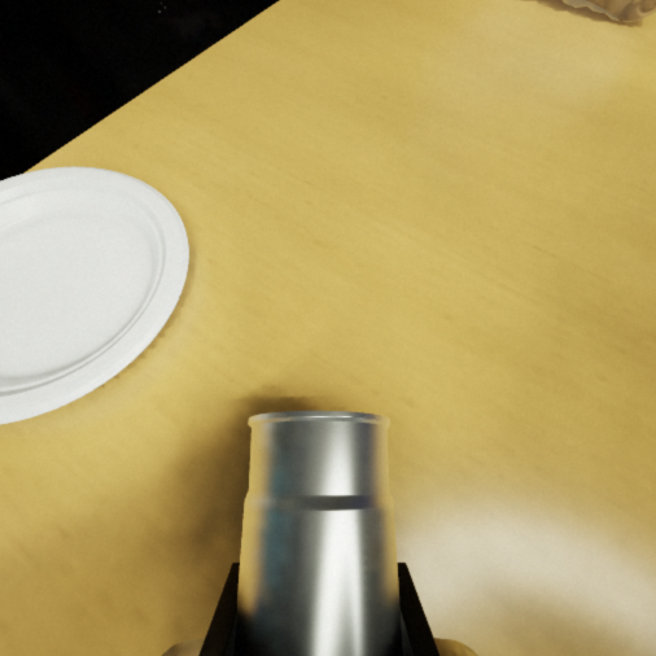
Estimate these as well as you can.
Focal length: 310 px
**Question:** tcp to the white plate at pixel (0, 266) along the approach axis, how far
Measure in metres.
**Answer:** 0.078m

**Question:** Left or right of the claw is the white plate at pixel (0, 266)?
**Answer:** left

